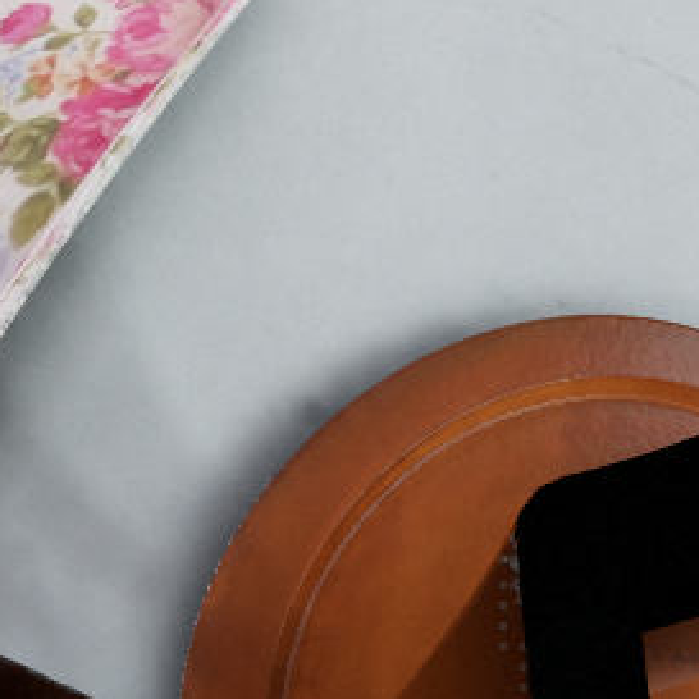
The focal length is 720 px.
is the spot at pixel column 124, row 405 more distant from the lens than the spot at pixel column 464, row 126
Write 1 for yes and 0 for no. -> 0
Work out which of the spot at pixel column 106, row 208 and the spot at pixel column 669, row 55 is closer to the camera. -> the spot at pixel column 106, row 208
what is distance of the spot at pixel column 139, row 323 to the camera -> 12 centimeters
